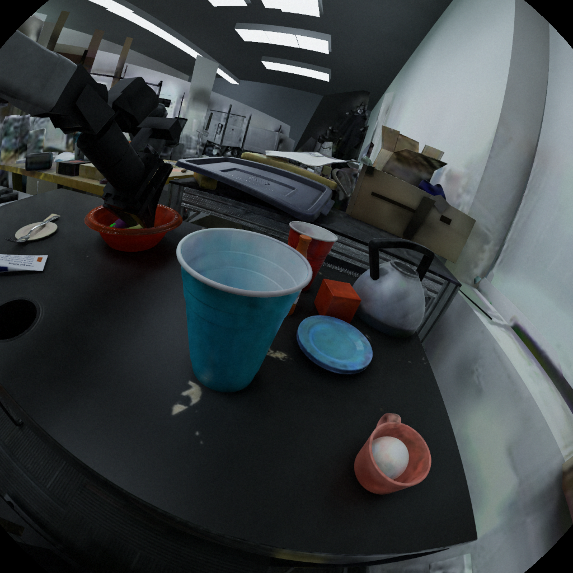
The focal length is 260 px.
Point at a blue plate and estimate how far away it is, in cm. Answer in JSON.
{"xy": [341, 349], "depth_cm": 29.9}
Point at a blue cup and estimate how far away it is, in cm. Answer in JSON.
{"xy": [224, 351], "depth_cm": 17.4}
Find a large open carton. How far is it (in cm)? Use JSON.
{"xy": [444, 228], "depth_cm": 69.0}
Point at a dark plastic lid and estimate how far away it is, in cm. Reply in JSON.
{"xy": [294, 191], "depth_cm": 61.5}
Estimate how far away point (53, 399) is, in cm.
13.4
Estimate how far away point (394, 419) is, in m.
0.181
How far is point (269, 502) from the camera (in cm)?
13.4
